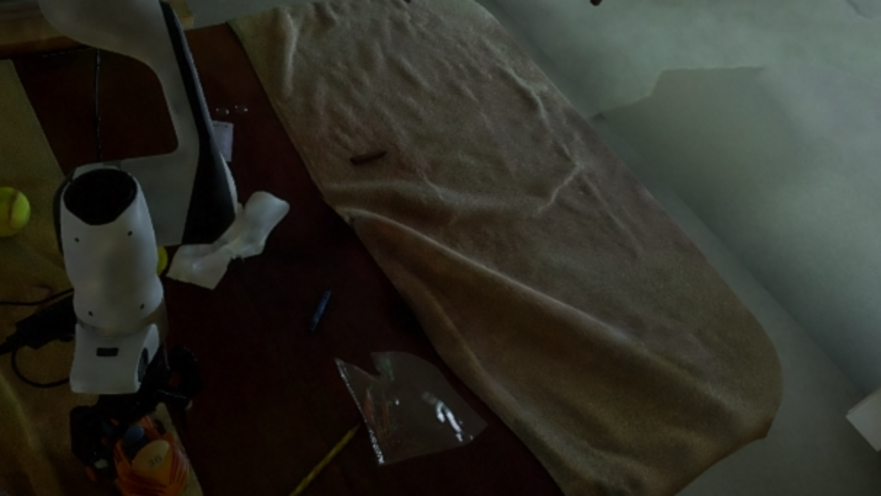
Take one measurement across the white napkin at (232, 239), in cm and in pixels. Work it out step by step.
True size ≈ 18.4 cm
Edge pixels: (180, 280), (284, 200)
Apparent size = sqrt((284 - 180)^2 + (280 - 200)^2) = 131 px
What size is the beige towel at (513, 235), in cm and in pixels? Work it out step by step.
True size ≈ 98.2 cm
Edge pixels: (318, 0), (707, 469)
Apparent size = sqrt((707 - 318)^2 + (469 - 0)^2) = 609 px
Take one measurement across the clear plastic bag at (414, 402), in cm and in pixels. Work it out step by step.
True size ≈ 14.6 cm
Edge pixels: (394, 350), (435, 452)
Apparent size = sqrt((435 - 394)^2 + (452 - 350)^2) = 110 px
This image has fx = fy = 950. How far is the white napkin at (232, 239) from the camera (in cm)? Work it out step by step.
Depth = focal length * true size / apparent size = 950 * 18.4 / 131 = 133.4 cm
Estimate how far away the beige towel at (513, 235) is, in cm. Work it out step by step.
Depth = focal length * true size / apparent size = 950 * 98.2 / 609 = 153.2 cm
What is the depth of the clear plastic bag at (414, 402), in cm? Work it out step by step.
Depth = focal length * true size / apparent size = 950 * 14.6 / 110 = 126.1 cm
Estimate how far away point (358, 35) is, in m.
1.73
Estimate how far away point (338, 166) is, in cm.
149.9
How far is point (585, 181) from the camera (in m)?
1.61
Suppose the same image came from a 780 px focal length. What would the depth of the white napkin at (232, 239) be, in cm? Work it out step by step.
Depth = focal length * true size / apparent size = 780 * 18.4 / 131 = 109.6 cm
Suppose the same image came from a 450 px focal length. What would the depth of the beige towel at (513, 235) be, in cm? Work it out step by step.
Depth = focal length * true size / apparent size = 450 * 98.2 / 609 = 72.6 cm
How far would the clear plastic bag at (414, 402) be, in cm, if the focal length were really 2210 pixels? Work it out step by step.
Depth = focal length * true size / apparent size = 2210 * 14.6 / 110 = 293.3 cm
